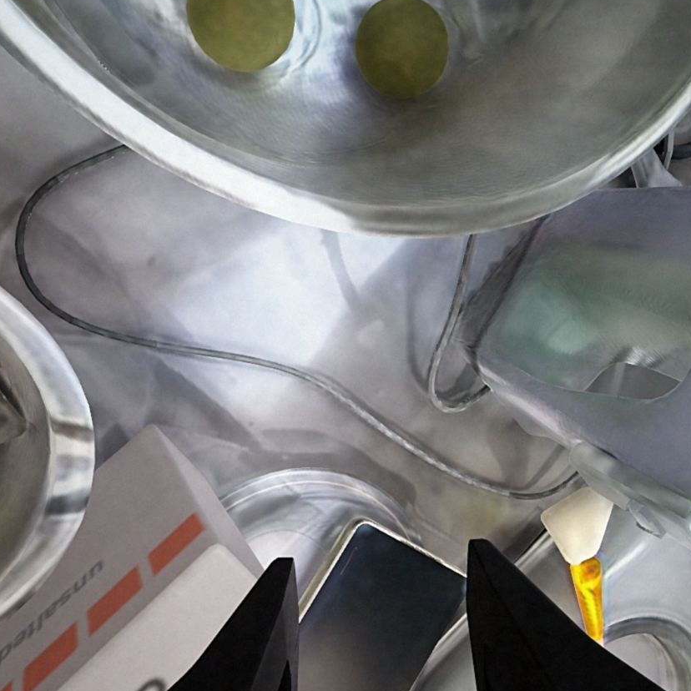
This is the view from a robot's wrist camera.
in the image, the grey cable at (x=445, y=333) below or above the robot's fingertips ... Above.
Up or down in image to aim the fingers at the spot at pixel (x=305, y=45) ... Up.
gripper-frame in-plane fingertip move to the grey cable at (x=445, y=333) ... 4.3 cm right; 6.2 cm down.
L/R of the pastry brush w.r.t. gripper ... Right.
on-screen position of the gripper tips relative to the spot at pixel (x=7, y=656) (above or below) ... Above.
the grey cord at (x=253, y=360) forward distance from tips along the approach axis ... 21.2 cm.
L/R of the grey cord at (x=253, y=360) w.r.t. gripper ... Left.
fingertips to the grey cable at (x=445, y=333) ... 24.5 cm.
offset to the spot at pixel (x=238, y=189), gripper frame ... 3.0 cm left; 4.6 cm up; 7.2 cm forward.
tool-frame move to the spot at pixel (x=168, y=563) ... 5.6 cm left; 6.0 cm down; 7.0 cm forward.
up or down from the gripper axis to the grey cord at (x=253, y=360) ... Down.
